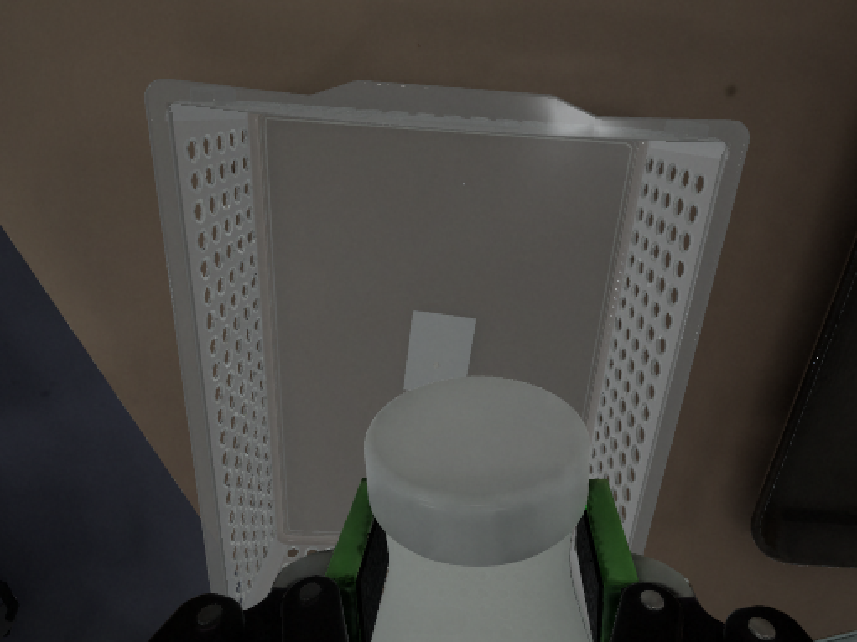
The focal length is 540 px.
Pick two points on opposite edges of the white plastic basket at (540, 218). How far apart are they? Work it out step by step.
Physical size ~ 21.6 cm
Opposite edges: (177, 347), (714, 275)
Size in pixels = sqrt((714 - 177)**2 + (347 - 275)**2) = 542 px
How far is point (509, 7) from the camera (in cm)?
24.2
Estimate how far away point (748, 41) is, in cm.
24.9
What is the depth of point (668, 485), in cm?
34.3
